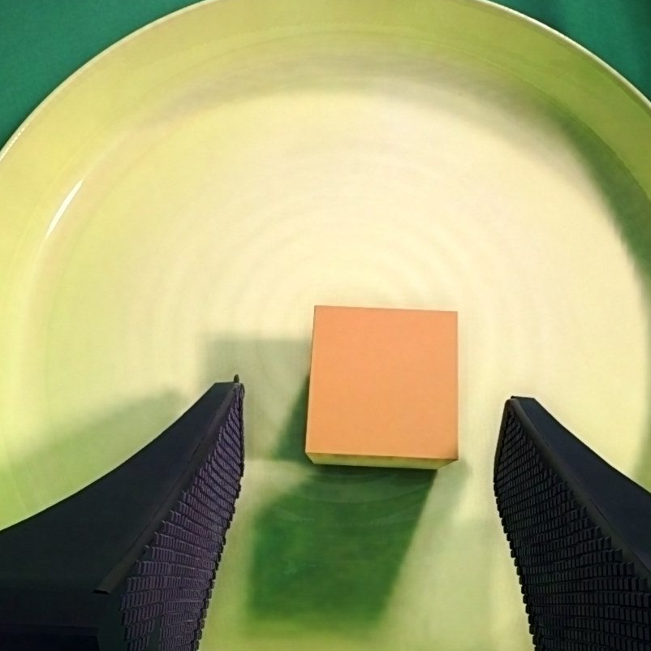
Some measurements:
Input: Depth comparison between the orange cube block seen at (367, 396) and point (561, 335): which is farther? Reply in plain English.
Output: Point (561, 335) sits farther back.
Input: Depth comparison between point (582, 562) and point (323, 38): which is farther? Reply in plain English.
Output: Point (323, 38) sits farther back.
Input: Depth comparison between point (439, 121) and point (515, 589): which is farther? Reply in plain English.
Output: Point (439, 121) sits farther back.
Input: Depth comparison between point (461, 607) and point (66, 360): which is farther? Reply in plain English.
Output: Point (66, 360) sits farther back.
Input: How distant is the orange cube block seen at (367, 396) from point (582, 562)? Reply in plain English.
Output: About 5.0 centimeters.
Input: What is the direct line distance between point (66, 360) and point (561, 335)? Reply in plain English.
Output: Roughly 12.4 centimeters in a straight line.
